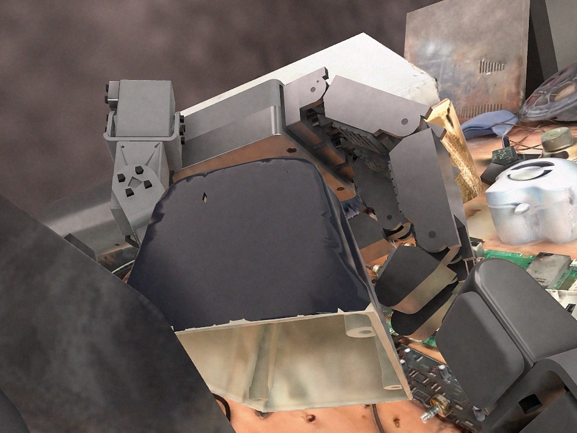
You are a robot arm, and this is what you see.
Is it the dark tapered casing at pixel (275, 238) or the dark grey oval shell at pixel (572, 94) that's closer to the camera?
The dark tapered casing

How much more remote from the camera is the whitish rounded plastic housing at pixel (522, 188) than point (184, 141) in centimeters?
Approximately 26.7 centimeters

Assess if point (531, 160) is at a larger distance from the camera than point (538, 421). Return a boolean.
True

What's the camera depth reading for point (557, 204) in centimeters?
Approximately 50.8 centimeters

